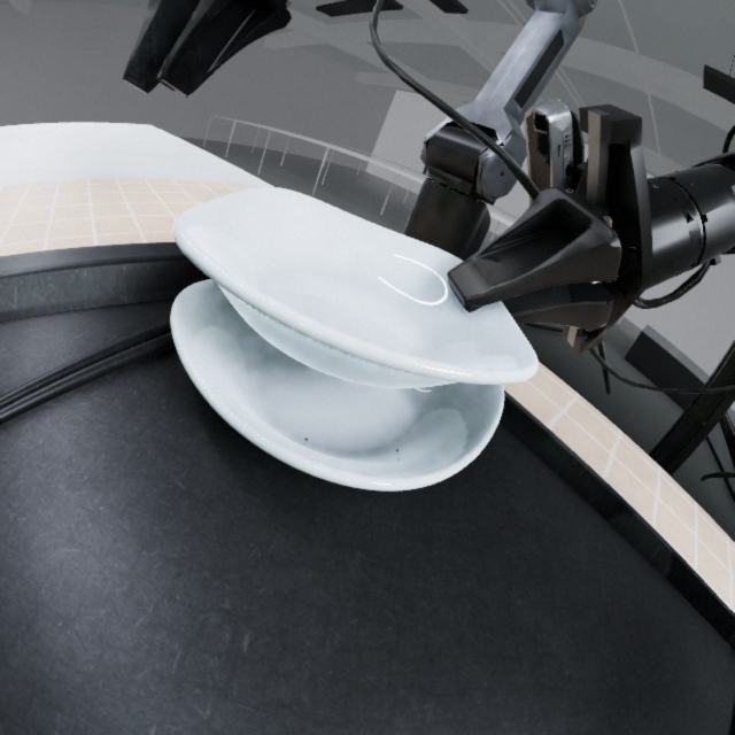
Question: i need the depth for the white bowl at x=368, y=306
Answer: Approximately 15.4 centimetres.

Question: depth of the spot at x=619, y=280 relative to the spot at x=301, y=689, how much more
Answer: About 9.1 centimetres.

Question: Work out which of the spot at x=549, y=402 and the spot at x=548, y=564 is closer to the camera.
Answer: The spot at x=548, y=564 is closer to the camera.

